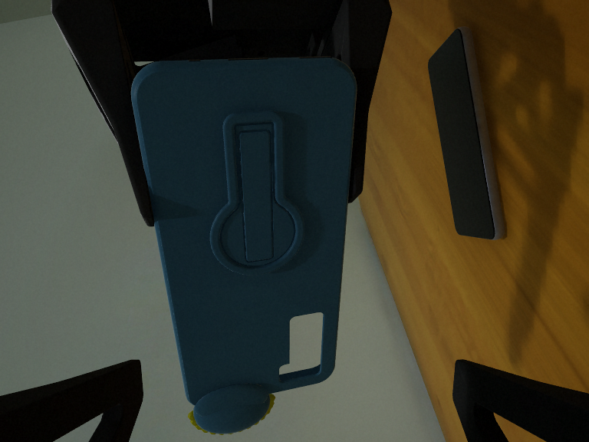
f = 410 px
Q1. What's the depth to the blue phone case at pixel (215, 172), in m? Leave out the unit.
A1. 0.149

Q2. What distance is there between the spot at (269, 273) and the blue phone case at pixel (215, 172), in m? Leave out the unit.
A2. 0.053

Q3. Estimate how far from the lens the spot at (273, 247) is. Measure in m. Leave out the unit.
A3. 0.171

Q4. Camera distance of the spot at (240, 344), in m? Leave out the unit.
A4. 0.192

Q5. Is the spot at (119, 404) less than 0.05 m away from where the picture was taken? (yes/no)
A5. no

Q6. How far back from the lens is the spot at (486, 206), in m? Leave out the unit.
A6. 0.305

